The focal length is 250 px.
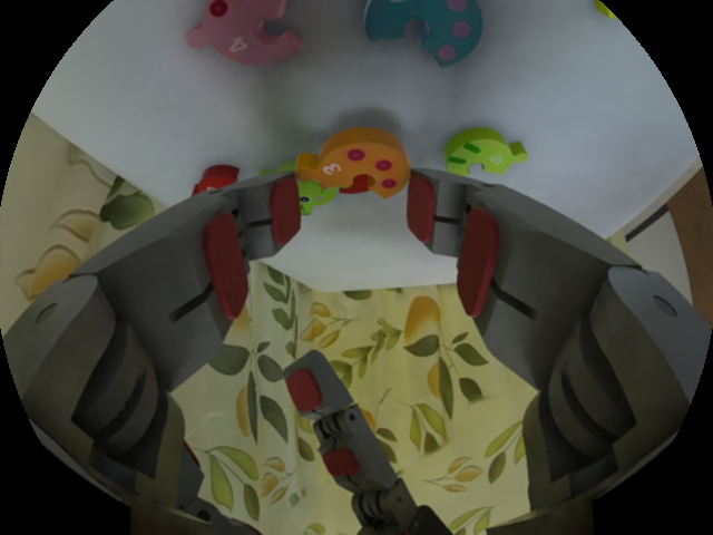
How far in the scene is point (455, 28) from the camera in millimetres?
64

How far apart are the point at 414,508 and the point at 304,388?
0.13 meters

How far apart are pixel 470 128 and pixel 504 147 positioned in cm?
2.6

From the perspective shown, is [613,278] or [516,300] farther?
[516,300]

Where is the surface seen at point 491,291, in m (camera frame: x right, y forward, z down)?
(0.035, 0.058, 0.006)

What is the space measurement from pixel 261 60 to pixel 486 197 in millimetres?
112

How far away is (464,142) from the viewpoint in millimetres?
135

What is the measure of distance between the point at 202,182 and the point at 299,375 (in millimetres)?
168

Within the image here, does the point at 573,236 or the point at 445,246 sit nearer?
the point at 573,236

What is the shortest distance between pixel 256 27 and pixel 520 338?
14.5 centimetres

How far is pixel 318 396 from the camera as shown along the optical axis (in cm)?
15.4

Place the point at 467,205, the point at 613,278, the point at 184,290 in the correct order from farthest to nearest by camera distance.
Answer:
the point at 467,205 > the point at 184,290 > the point at 613,278

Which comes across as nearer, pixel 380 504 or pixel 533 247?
pixel 533 247

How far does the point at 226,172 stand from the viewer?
0.542 feet

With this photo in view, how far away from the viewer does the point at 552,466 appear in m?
0.02

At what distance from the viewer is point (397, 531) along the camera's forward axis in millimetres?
99

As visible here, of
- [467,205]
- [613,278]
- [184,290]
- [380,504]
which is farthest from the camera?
[380,504]

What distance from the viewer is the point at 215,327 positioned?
59 mm

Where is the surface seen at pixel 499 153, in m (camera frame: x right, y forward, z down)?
(0.097, 0.137, -0.077)

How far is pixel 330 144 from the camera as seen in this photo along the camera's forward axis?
0.11m

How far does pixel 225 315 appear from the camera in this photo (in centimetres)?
6.6

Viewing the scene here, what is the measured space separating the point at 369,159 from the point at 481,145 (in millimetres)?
80

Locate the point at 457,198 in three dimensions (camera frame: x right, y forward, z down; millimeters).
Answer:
(42, 96, -29)
